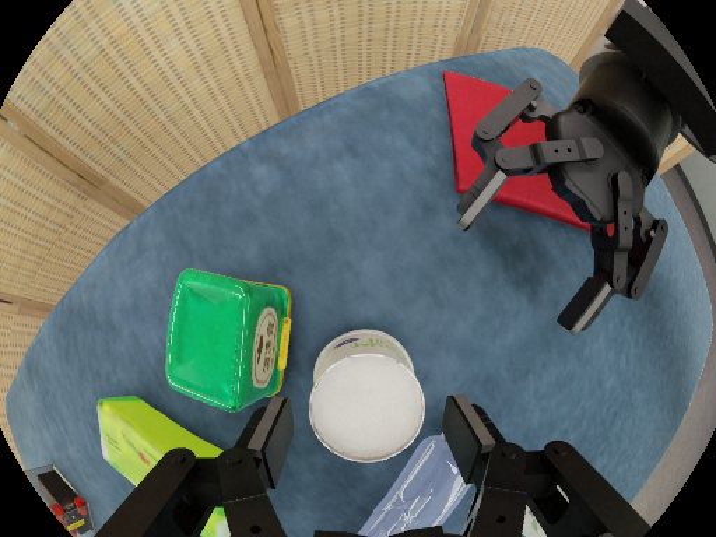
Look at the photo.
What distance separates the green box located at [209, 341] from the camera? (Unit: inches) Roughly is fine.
5
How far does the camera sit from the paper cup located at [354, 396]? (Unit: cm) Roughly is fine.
11
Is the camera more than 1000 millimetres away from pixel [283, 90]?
No
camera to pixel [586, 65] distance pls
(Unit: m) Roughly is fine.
0.10
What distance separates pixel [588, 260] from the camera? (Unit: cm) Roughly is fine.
22
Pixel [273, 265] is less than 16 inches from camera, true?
Yes
